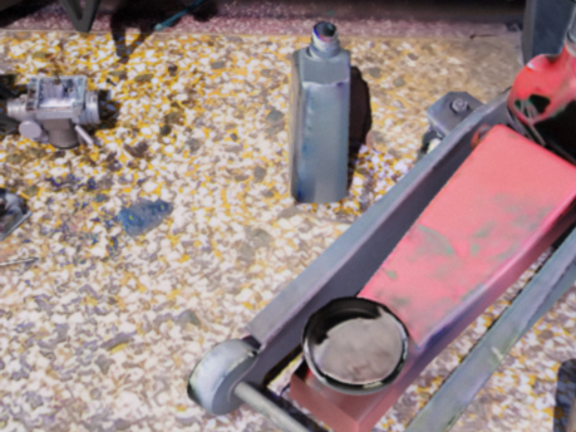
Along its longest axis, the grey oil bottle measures 0.7 feet.
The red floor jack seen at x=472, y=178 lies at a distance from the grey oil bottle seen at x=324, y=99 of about 0.6 feet.
